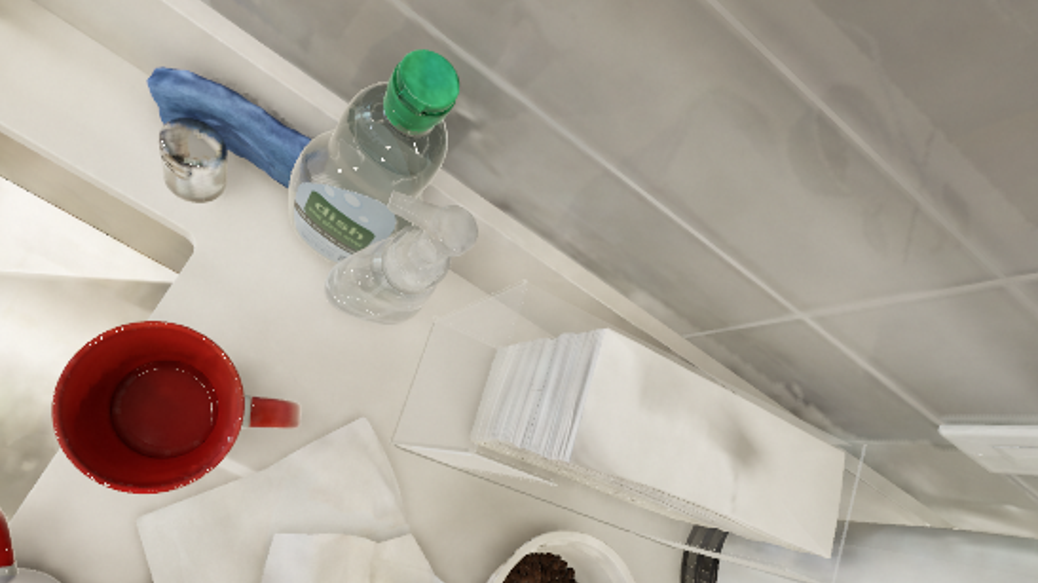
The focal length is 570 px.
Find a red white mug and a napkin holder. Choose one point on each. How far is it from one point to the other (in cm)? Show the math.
Red white mug: pixel (173, 401), depth: about 39.4 cm
Napkin holder: pixel (450, 399), depth: about 38.0 cm
Difference across the image: about 19.2 cm
Depth difference = 39.4 - 38.0 = 1.4 cm
Straight-line distance = sqrt(difference across the image^2 + depth difference^2) = sqrt(19.2^2 + 1.4^2) = 19.3 cm
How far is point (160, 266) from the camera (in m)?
0.56
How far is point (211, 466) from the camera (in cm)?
29.9
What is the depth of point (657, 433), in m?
0.35
